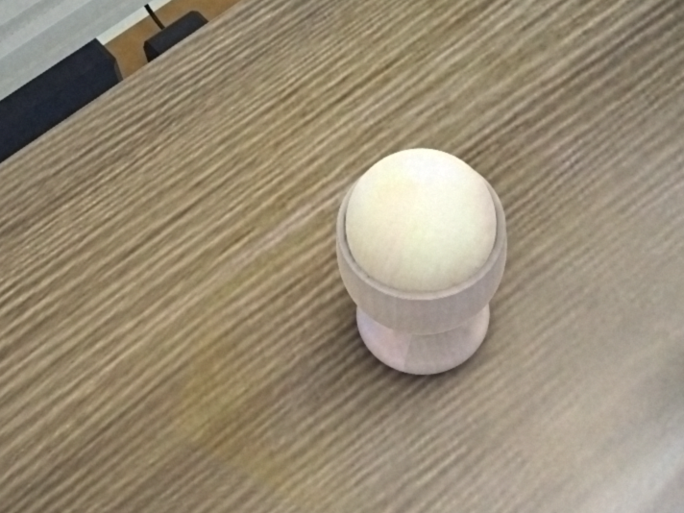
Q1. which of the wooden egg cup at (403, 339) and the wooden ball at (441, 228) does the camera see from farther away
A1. The wooden egg cup.

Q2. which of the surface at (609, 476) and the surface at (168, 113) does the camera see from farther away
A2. The surface at (168, 113).

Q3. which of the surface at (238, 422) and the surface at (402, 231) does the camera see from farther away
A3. The surface at (238, 422).

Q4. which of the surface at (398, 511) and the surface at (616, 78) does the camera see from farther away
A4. The surface at (616, 78).

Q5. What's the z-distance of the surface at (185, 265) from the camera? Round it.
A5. ~17 in.

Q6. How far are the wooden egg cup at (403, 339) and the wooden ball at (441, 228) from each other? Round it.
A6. ~3 in.

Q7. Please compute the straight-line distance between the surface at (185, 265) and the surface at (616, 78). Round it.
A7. ~6 in.

